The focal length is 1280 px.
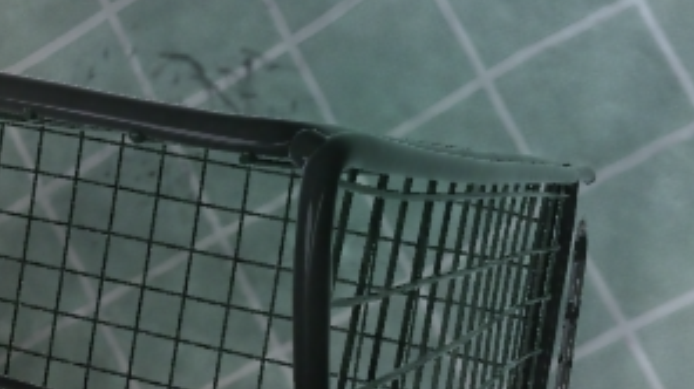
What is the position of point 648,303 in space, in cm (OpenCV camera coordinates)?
(8.1, 2.9, 34.7)

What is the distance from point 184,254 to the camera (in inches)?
15.42

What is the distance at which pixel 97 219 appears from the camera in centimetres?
40.0

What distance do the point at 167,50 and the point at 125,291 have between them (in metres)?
0.076

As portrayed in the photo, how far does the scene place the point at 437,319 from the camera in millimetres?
368

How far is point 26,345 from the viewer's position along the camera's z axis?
16.13 inches

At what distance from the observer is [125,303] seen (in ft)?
1.307

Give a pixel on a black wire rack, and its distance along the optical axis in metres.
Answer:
(533, 366), 0.313 metres

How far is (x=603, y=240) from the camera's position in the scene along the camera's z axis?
349 millimetres

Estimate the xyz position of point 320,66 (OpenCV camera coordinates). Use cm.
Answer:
(-0.8, -3.8, 37.7)

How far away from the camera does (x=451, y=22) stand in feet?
1.185

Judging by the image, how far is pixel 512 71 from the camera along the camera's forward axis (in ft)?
1.159
